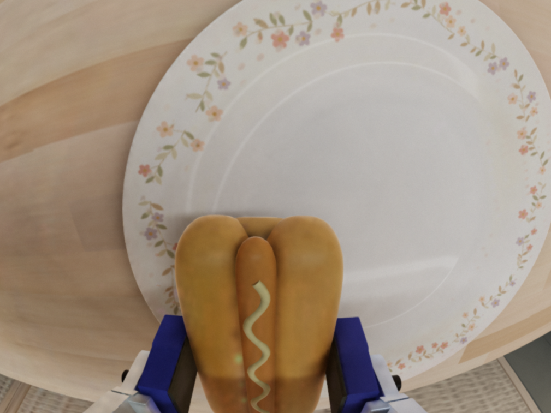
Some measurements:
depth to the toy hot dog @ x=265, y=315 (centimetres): 7
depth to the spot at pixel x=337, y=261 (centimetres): 7
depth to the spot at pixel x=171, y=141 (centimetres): 11
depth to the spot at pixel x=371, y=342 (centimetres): 18
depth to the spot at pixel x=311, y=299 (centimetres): 7
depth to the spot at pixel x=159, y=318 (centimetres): 14
